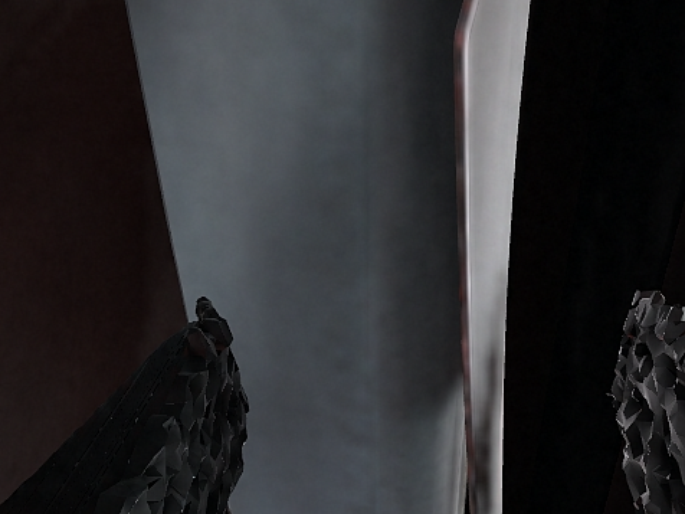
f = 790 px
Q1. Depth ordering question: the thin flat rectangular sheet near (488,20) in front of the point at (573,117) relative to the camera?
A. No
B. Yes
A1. B

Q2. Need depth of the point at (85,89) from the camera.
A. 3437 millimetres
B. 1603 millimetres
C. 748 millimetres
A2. C

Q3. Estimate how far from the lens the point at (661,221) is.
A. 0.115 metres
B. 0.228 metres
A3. B

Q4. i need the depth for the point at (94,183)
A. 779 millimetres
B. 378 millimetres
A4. A

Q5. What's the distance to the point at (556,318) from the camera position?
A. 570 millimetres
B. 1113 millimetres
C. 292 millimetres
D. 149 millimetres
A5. A

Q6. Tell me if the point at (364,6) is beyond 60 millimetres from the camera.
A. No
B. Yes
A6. B

